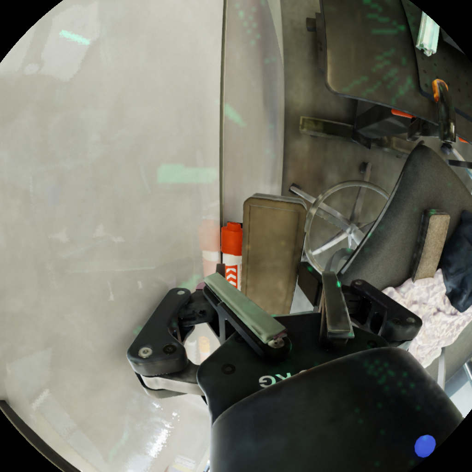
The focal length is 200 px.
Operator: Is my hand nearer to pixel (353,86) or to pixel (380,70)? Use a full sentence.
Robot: Relative to the fingertips, the closer of pixel (353,86) and pixel (380,70) is pixel (353,86).
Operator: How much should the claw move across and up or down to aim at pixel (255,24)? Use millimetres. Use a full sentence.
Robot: Lining up the fingers on pixel (255,24) means moving them 17mm to the right and 357mm up.
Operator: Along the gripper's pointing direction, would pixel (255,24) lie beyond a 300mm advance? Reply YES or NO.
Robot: NO
